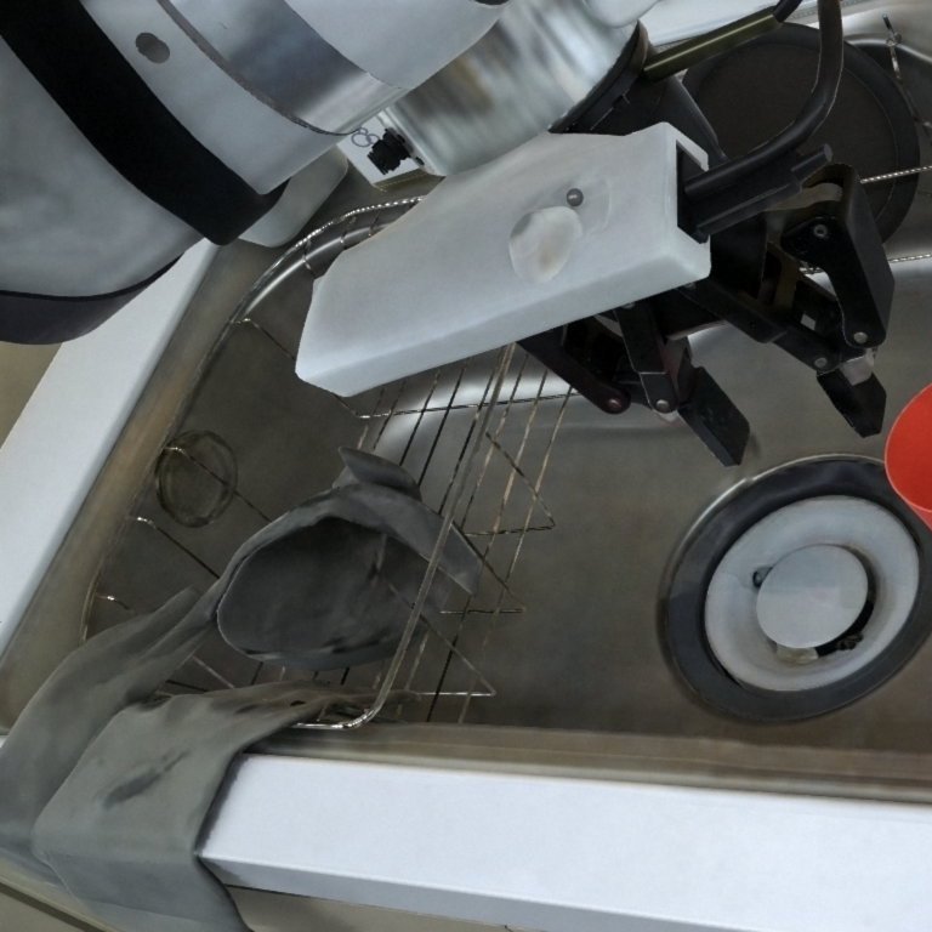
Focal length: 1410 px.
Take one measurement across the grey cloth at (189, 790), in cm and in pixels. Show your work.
Physical span ≈ 15.4 cm
Endpoints: (117, 928), (244, 686)
Apparent span = √((244 - 117)² + (928 - 686)²) = 273 px
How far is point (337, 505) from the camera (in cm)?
82.2
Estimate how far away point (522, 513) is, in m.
1.007
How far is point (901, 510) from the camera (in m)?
0.877
